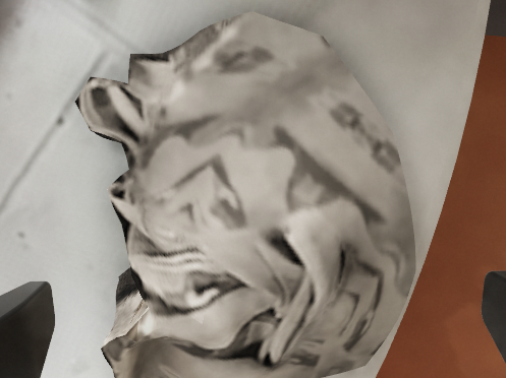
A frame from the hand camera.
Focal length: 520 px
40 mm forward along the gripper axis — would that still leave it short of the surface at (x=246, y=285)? nope
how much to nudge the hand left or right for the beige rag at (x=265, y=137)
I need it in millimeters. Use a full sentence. Measured left/right from the fingertips, the beige rag sits 2 mm to the right.
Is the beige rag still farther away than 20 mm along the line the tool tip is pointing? yep
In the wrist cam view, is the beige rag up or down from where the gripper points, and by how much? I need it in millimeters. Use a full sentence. The gripper's vertical error to the beige rag, expressed in its own frame, is 27 mm up.
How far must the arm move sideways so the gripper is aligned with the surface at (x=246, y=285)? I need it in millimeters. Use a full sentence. The sideways correction needed to align the end effector with the surface at (x=246, y=285) is 2 mm to the left.
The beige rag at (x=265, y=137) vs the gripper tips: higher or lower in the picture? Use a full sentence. In the picture, the beige rag at (x=265, y=137) appears higher than the gripper tips.
